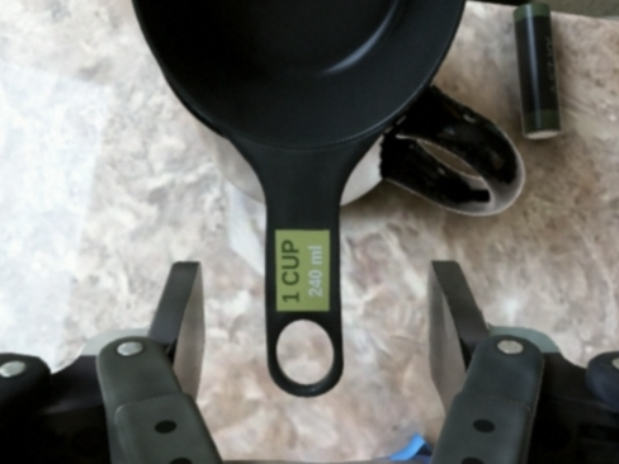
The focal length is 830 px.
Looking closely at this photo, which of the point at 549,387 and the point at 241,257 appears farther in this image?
the point at 241,257

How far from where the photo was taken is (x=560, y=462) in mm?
142

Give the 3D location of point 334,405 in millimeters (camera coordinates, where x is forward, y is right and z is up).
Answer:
(304, 9, -64)

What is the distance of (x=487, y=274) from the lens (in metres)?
0.309

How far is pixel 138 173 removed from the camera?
0.316 m

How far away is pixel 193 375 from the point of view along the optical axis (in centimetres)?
16.8

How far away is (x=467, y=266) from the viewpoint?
31.0cm

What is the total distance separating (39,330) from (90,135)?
7.6 cm

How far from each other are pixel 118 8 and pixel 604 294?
0.216 meters

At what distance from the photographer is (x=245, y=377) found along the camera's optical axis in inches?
12.01

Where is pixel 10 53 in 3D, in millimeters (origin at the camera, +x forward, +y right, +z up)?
(323, -117, 70)

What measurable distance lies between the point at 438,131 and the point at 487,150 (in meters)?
0.015

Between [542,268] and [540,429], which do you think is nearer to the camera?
[540,429]

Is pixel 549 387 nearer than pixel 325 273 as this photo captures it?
Yes

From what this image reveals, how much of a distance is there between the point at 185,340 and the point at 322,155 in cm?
7.1

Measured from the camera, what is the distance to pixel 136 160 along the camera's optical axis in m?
0.317

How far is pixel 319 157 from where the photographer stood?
0.701 feet
